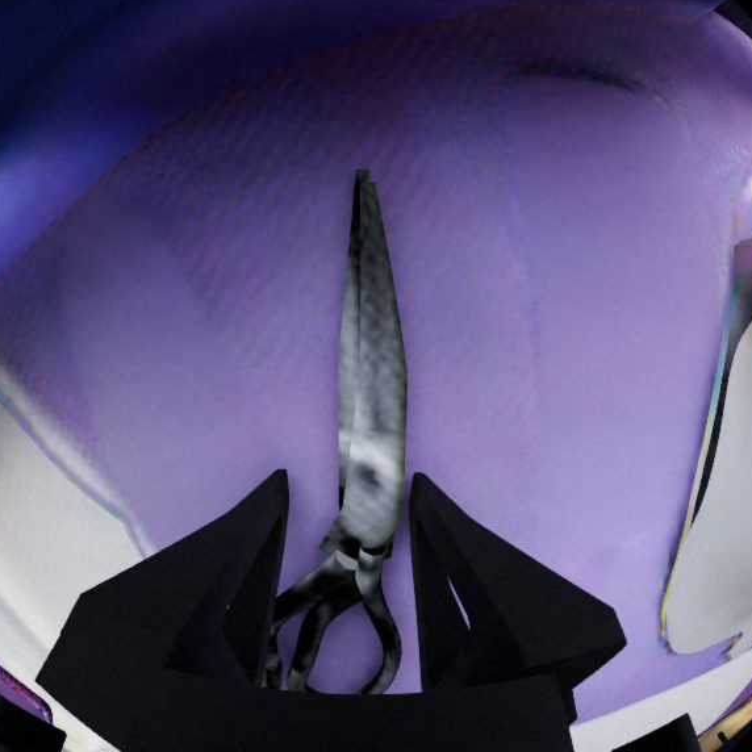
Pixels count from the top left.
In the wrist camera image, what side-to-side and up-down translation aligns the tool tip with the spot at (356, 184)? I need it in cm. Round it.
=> 0cm right, then 9cm up
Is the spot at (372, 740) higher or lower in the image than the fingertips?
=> lower
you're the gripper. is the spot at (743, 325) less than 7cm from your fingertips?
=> no
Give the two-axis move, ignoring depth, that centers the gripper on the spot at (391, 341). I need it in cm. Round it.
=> 1cm right, then 5cm up
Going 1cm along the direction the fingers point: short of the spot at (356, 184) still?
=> yes
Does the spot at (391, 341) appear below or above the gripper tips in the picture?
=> above
